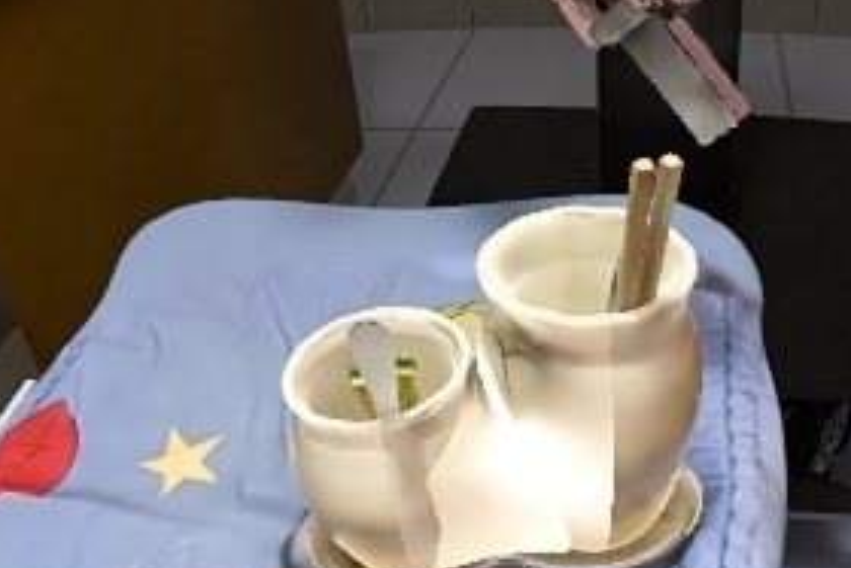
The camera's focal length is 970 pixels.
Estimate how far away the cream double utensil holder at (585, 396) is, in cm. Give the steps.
Physical span ~ 16.6 cm
Edges: (292, 422), (701, 360)
Span in the image = sqrt((701 - 292)**2 + (422 - 360)**2) = 414 px
Distance = focal length * physical span / span in the image = 970 * 16.6 / 414 = 38.9 cm
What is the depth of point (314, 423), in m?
0.369
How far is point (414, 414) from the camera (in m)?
0.370
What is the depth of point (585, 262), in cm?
42.6
